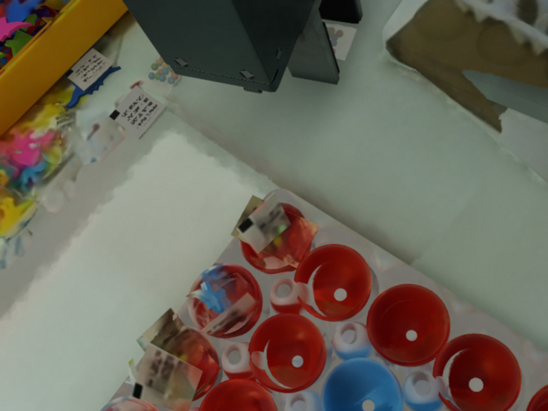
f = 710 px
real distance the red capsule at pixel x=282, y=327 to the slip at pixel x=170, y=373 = 4.8 centimeters
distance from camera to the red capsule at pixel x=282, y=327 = 28.6 centimeters
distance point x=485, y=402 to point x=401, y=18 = 17.5 centimeters
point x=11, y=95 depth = 37.3 centimeters
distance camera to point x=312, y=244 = 30.6 centimeters
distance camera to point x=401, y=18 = 33.2 centimeters
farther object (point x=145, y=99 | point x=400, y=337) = point x=145, y=99
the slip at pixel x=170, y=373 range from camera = 27.2 centimeters
